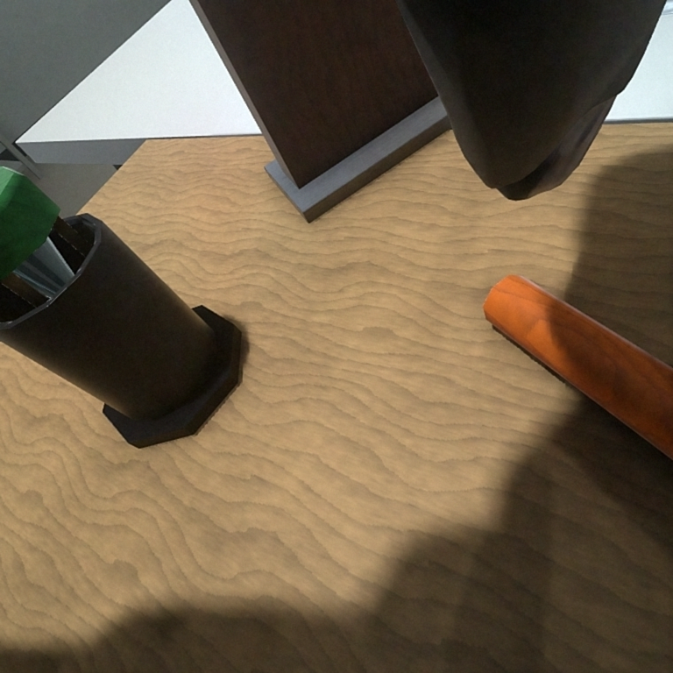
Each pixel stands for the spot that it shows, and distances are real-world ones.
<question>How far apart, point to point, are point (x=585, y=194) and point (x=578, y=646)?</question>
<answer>Close to 5.6 in.</answer>
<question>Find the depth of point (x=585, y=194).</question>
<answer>I'd say 6.6 in.</answer>
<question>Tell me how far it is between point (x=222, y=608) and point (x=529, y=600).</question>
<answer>Approximately 3.3 in.</answer>
